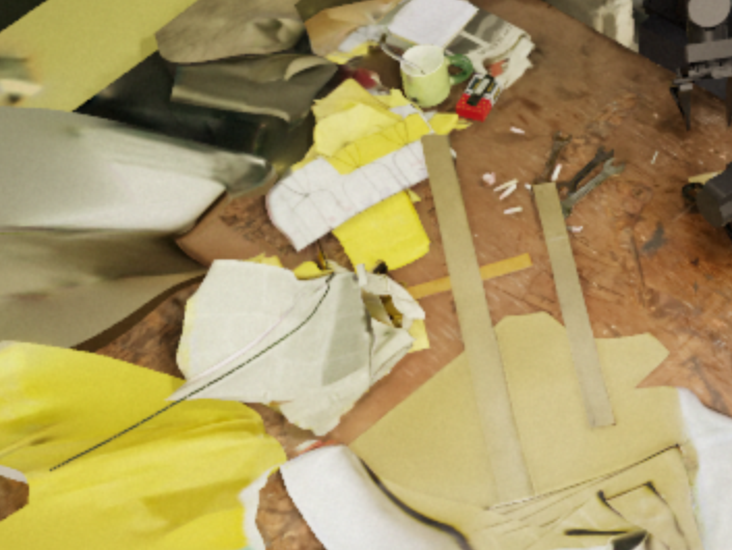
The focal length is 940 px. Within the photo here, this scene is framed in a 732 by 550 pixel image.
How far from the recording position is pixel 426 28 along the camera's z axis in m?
1.950

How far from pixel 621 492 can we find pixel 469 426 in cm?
24.7

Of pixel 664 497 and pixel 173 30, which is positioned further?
pixel 173 30

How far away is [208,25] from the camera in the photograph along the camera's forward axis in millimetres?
2028

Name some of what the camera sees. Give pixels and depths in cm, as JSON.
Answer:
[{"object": "large tan sheet", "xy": [558, 399], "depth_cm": 145.8}, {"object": "newspaper", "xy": [509, 50], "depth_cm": 188.1}]

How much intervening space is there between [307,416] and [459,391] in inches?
9.66

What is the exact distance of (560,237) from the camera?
5.301 feet

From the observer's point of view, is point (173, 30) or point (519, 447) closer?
point (519, 447)

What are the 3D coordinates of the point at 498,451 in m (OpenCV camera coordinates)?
(0.202, 0.269, 1.428)

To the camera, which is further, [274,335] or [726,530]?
[274,335]

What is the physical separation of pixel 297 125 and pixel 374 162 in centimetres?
20.5

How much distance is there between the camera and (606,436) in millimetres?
1409

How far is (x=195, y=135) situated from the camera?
1967mm

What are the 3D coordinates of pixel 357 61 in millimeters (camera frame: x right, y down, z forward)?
(-18, -441, 1945)

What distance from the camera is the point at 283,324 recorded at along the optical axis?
1.561m

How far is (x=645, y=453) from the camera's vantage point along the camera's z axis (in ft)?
4.510

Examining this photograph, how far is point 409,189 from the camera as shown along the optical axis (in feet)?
5.771

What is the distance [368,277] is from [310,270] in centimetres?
13.8
